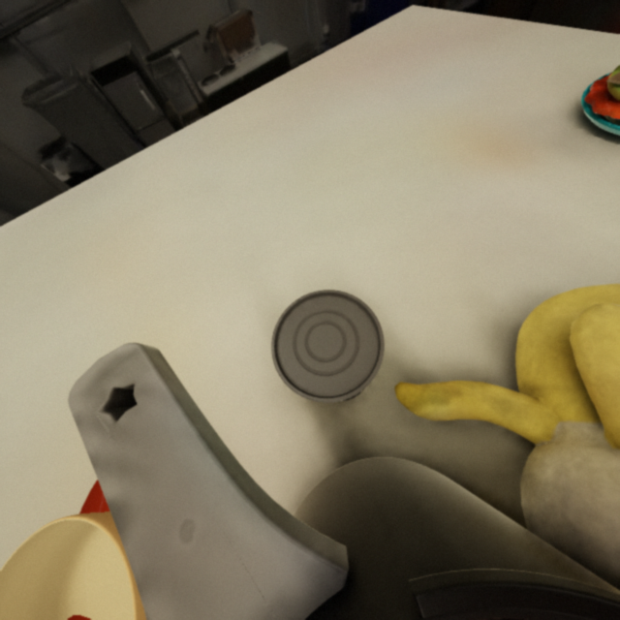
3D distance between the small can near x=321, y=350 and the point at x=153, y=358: 5.2 cm
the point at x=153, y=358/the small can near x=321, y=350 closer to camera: the point at x=153, y=358
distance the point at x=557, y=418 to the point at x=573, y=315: 4.4 cm
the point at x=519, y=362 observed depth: 9.6 cm
